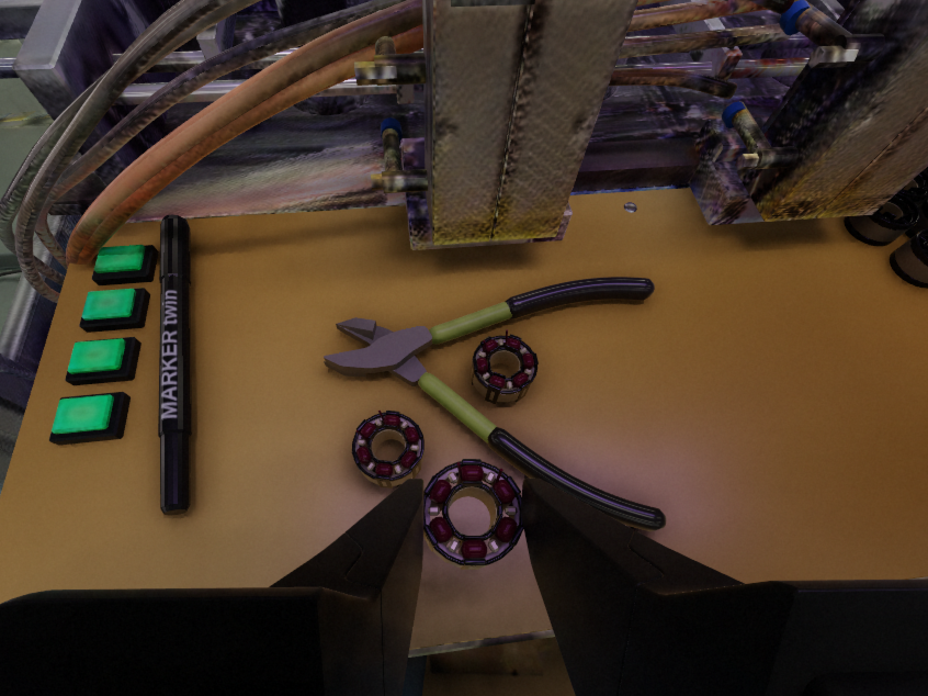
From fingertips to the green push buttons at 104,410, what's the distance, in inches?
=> The fingertips are 5.9 inches from the green push buttons at 104,410.
